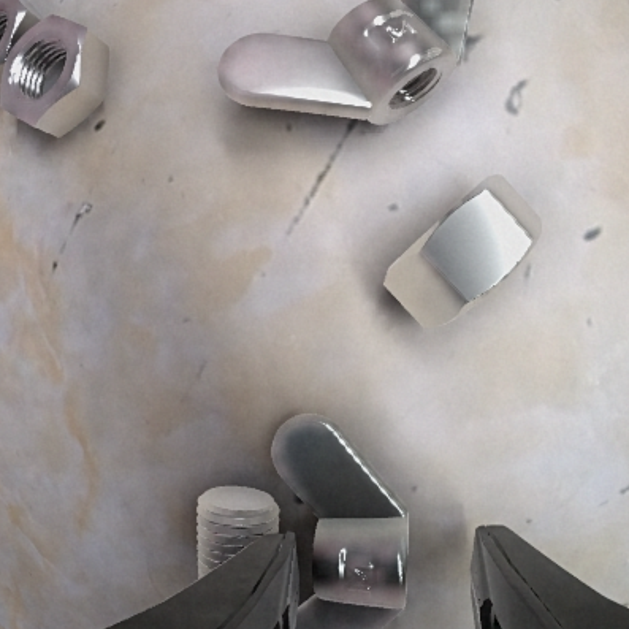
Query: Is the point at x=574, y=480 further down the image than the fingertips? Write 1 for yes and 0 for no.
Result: 0
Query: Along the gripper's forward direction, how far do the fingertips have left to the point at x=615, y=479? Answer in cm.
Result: 1.7 centimeters
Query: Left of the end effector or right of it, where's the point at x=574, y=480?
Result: right
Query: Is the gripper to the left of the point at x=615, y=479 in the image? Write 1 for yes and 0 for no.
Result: 1
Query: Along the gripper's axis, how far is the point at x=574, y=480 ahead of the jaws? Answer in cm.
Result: 1.7 centimeters
